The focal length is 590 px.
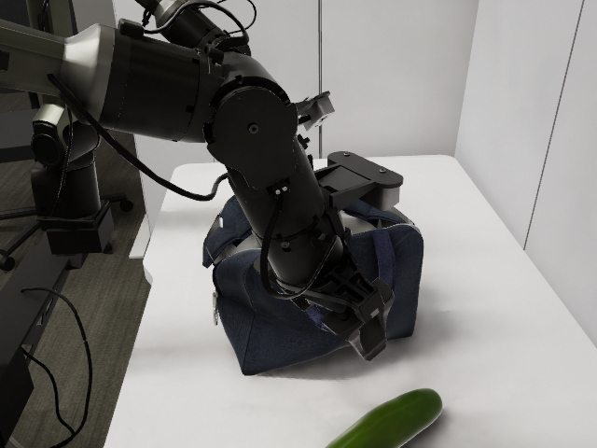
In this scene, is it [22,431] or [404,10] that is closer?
[404,10]

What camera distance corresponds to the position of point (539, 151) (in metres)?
0.880

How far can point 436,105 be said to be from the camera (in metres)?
1.251

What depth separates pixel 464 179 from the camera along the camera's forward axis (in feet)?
3.814

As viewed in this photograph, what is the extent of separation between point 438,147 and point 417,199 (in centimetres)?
25.6

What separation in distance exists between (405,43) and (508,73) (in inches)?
10.36

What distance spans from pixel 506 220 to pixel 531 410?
1.412 feet

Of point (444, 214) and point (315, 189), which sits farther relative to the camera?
point (444, 214)

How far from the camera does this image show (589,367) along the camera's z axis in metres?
0.693

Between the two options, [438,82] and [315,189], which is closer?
[315,189]

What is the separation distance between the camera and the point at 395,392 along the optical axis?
664 millimetres

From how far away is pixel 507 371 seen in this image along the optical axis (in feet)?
2.265

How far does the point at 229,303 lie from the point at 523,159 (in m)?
0.538

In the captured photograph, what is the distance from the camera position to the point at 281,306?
0.637 m

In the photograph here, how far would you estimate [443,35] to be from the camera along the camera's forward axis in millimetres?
1183

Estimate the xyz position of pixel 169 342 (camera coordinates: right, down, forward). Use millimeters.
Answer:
(-163, 149, 747)

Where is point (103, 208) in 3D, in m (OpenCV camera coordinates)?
(-0.324, -0.026, 0.979)
